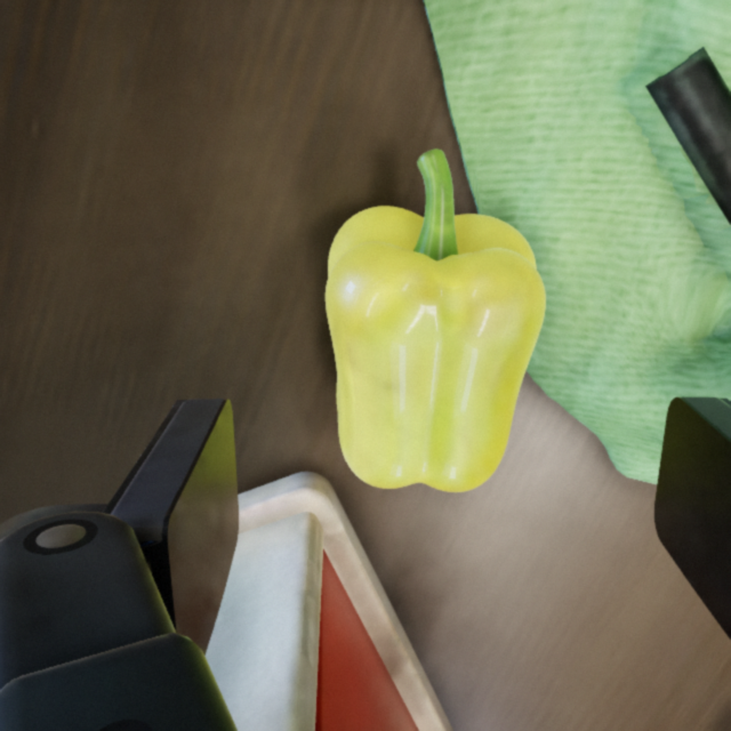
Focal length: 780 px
Question: How far is the spot at <576, 664> away from the spot at <360, 340> (m)? Round it. Answer in JSON.
Answer: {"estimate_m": 0.14}

Question: Can you tell me which is farther away, the spot at <576, 664> or the spot at <538, 327>? Answer in JSON.
Answer: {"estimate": "spot at <576, 664>"}

Question: Checking: how far is the spot at <520, 166> from my camera right now (m)? Round it. Answer in JSON.
Answer: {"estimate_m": 0.17}

Question: Along the viewing direction, how far away is the yellow pepper seen at <418, 324> (m)? Round it. Answer in JSON.
Answer: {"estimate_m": 0.14}

